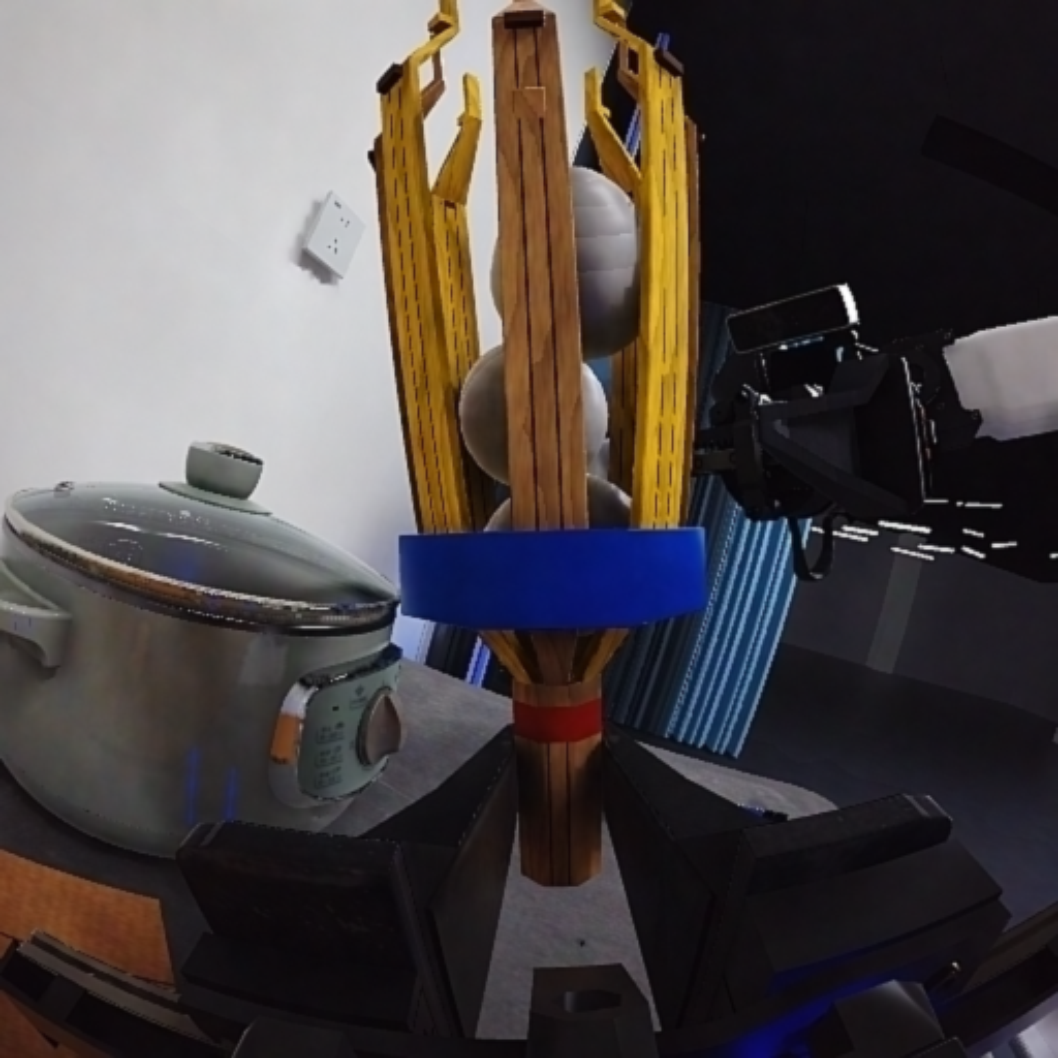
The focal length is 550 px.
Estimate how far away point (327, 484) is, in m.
0.775
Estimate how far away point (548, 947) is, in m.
0.220
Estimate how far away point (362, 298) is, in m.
0.716
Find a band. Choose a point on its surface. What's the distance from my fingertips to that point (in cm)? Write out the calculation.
Where the fingertips would meet: pixel (556, 741), depth ≈ 12.4 cm
Band: pixel (668, 561), depth ≈ 9.4 cm
Ahead = object depth - fingertip depth = 9.4 - 12.4 = -3.0 cm
Right of the fingertips ≈ 1.8 cm
Down from the fingertips ≈ -4.5 cm
Straight-line distance = √(ahead² + right² + down²) = √((-3.0)² + 1.8² + (-4.5)²) = 5.7 cm
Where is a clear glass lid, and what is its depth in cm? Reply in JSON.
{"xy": [253, 569], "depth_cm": 20.3}
